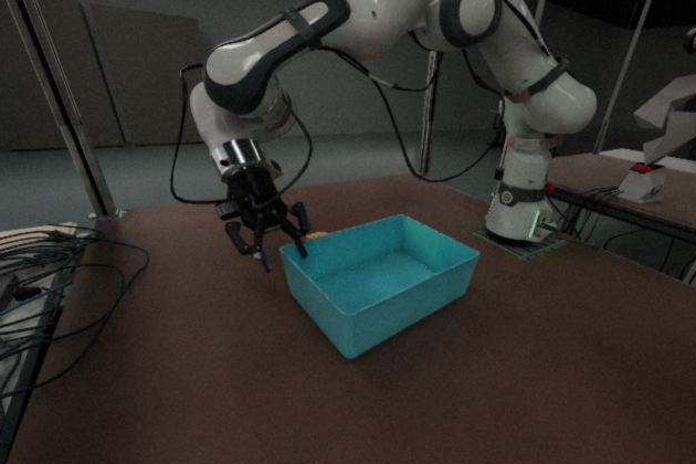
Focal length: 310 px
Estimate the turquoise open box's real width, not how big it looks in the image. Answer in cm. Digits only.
33
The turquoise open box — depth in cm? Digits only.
44
